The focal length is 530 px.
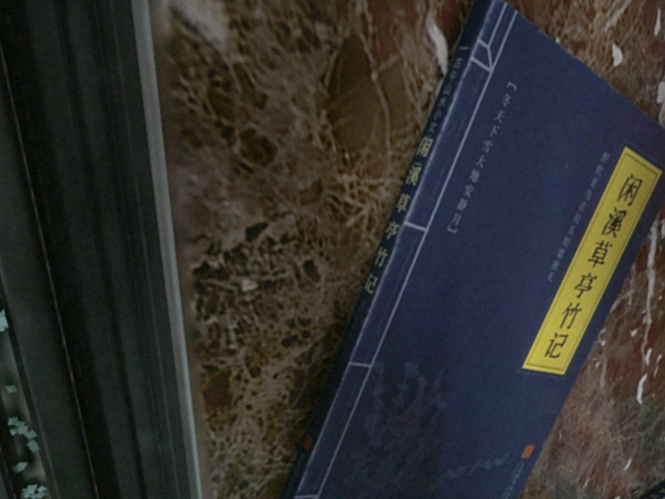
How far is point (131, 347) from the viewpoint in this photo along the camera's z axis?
167mm

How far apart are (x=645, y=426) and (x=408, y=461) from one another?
0.647 ft

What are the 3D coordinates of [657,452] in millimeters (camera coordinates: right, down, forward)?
(205, 128, 335)

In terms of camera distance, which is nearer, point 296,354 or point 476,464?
point 296,354

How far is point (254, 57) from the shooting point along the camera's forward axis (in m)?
0.129

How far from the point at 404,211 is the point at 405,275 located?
2.0 cm

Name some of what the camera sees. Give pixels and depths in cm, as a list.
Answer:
- blue-purple book [386, 439]: 18.5 cm

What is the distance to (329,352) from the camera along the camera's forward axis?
169 mm

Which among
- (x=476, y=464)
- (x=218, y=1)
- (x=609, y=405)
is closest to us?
(x=218, y=1)

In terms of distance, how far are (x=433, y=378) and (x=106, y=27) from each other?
5.80 inches

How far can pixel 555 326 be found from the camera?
0.709ft

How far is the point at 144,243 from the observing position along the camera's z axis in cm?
14.7

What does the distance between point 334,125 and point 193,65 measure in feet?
0.134

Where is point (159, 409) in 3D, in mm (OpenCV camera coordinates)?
(-57, 52, 168)

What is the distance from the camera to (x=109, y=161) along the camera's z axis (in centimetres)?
14.7

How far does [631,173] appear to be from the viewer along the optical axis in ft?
0.687

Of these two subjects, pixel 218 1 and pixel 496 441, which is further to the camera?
pixel 496 441

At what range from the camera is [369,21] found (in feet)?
0.464
